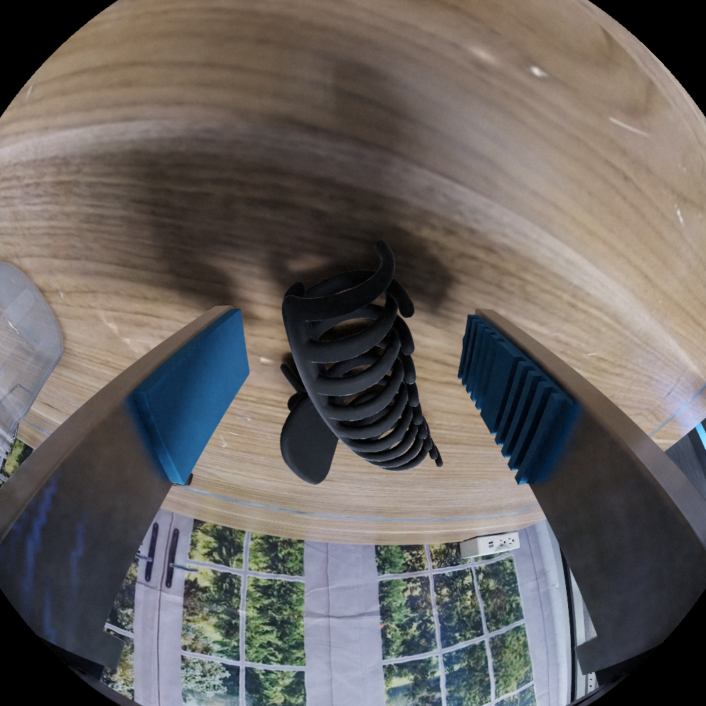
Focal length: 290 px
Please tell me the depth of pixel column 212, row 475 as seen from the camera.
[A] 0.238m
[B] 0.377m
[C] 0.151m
[A] 0.238m
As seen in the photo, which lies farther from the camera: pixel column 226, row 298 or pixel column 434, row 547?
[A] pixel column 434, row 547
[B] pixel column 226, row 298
[A] pixel column 434, row 547
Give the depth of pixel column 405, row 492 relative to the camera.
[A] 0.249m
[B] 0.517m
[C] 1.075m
[A] 0.249m
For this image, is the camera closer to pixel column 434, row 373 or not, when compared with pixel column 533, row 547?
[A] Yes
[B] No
[A] Yes
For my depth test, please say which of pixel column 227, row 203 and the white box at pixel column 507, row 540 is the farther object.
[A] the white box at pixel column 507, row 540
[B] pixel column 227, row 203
[A] the white box at pixel column 507, row 540
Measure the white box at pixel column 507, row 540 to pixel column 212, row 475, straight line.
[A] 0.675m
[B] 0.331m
[A] 0.675m
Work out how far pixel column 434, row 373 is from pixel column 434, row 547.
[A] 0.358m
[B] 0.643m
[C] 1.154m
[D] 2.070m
[B] 0.643m
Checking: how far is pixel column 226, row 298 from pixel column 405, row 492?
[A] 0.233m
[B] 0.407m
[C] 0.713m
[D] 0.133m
[A] 0.233m
